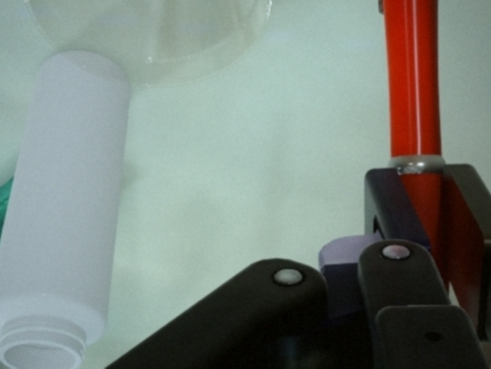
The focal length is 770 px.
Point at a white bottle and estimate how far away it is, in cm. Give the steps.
Pixel: (68, 282)
Edge pixels: (8, 204), (116, 228)
Span in the image = √((116 − 8)² + (228 − 204)²) = 111 px
Actual span ≈ 5.1 cm
Depth = focal length × actual span ÷ span in the image = 770 × 5.1 ÷ 111 = 35.4 cm
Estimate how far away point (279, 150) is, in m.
0.482
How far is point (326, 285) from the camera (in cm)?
11.9
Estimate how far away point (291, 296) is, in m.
0.114
